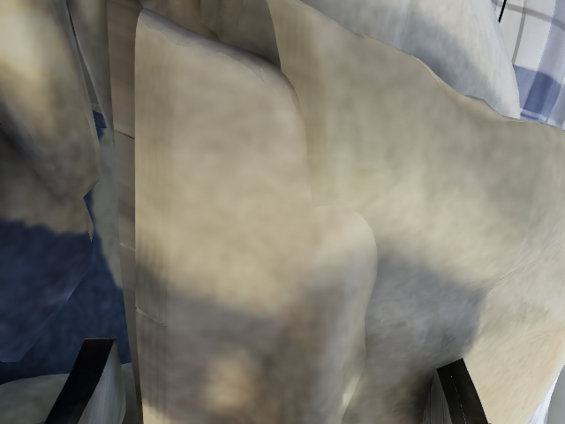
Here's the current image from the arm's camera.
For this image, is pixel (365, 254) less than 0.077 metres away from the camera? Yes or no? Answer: No
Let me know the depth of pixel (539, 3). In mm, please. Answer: ~1032 millimetres
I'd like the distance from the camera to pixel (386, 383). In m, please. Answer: ~0.134 metres
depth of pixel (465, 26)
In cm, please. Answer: ~17.4 centimetres
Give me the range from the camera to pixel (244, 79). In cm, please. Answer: ~9.1 centimetres
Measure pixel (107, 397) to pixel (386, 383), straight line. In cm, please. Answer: ~5.7 centimetres
